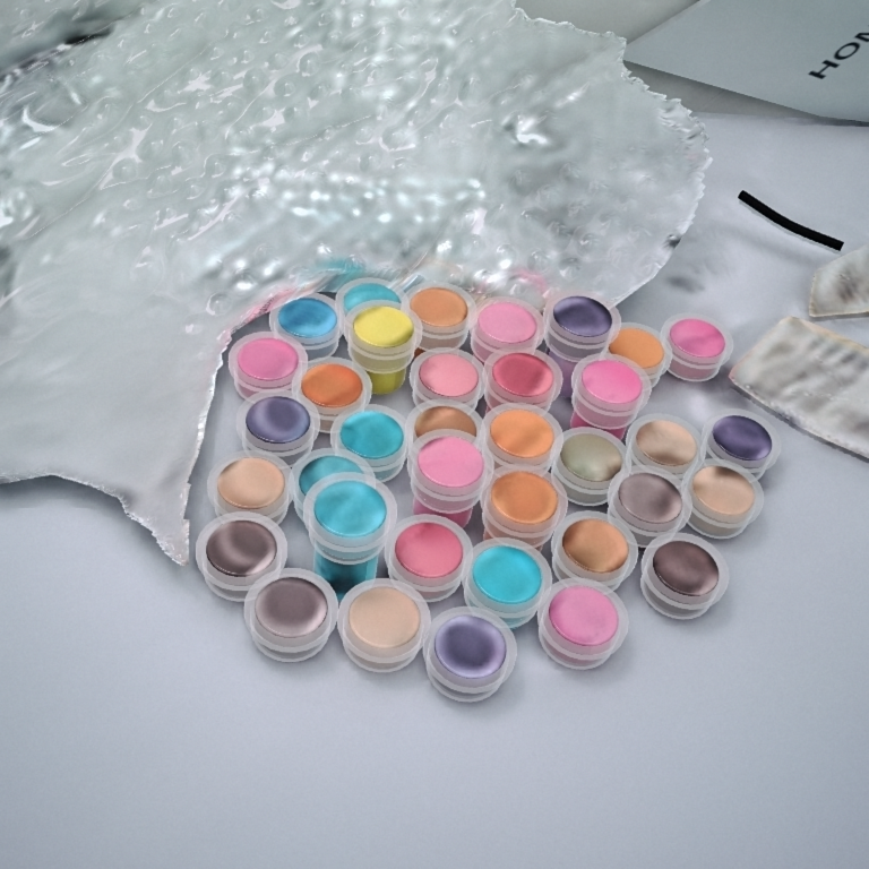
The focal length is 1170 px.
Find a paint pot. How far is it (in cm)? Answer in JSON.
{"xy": [378, 639], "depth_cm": 31.0}
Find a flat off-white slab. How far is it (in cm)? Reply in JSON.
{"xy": [820, 364], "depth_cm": 41.5}
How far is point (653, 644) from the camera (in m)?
0.334
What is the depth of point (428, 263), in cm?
41.0
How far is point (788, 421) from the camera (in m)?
0.399
